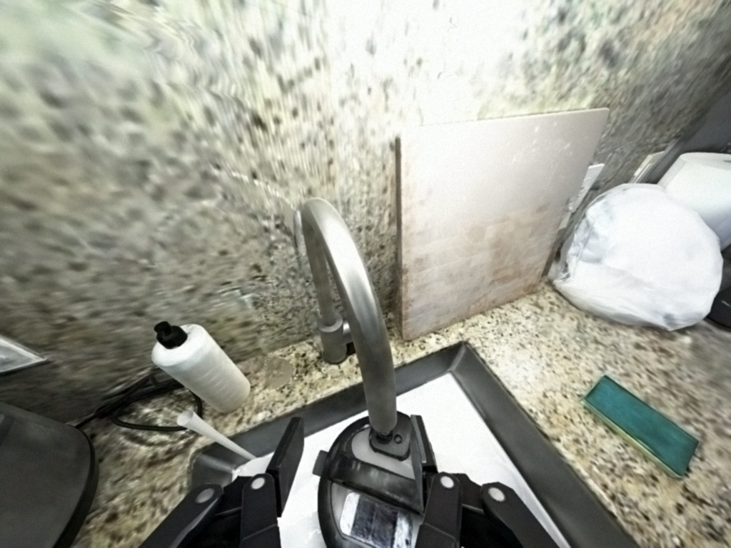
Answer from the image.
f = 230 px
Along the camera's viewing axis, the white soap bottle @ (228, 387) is 0.35 metres out.
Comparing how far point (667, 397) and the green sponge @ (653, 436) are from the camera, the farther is point (667, 397).
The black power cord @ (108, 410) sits 0.37 metres from the camera.
